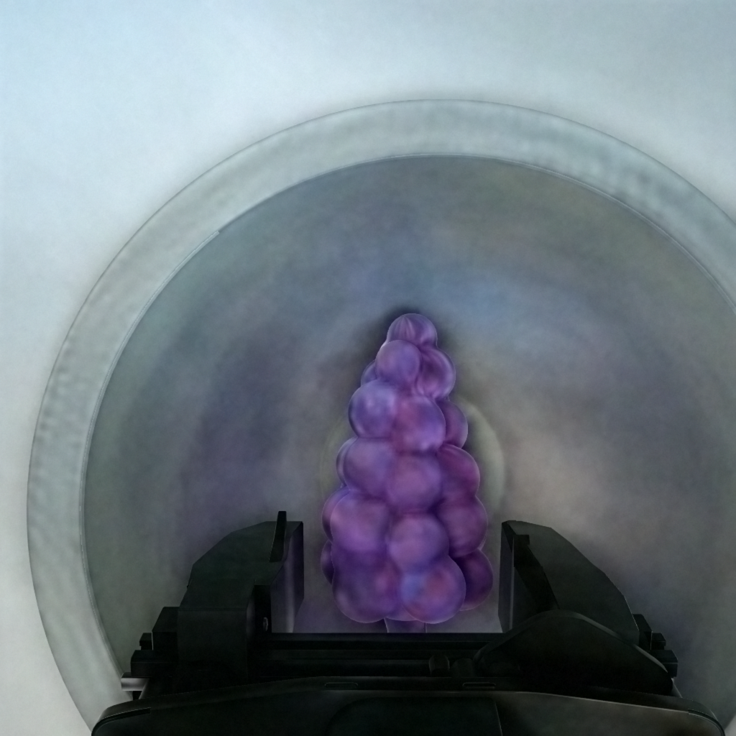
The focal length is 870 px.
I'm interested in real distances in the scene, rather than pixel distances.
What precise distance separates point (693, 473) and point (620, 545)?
1.06 inches

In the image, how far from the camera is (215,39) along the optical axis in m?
0.171

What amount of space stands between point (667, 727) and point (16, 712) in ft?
0.404

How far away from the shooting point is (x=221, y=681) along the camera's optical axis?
153 millimetres

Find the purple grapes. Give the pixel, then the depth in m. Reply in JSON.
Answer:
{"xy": [414, 483], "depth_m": 0.194}

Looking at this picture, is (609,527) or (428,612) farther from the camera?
(609,527)

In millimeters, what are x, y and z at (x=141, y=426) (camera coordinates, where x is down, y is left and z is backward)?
(13, 50, -192)

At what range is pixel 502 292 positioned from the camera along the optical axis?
21.2cm

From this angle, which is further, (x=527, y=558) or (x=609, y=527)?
(x=609, y=527)

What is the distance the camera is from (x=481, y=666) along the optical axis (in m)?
0.146

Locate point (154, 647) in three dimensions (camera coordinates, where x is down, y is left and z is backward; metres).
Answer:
(0.051, 0.039, -0.161)

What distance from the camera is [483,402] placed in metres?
0.228

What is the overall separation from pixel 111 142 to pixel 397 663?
11.3cm

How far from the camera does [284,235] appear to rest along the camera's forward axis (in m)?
0.189

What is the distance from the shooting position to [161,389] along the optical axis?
0.637 feet

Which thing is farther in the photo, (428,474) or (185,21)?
(428,474)

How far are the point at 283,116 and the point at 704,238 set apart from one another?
85 millimetres

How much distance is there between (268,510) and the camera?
224 mm
